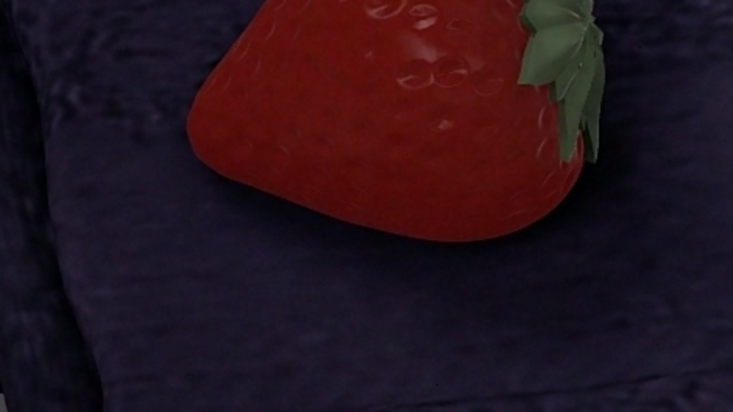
What depth would a depth sensor at the camera report for the red toy food at <434, 72>? A rough figure will do.
Answer:
0.62 metres.
how about point <332, 47>, is it farther than 1.2 metres from the camera
True or false?
Answer:
False.
How far from the camera would you say point <262, 47> is? A rough figure will do.
Answer:
0.64 metres.
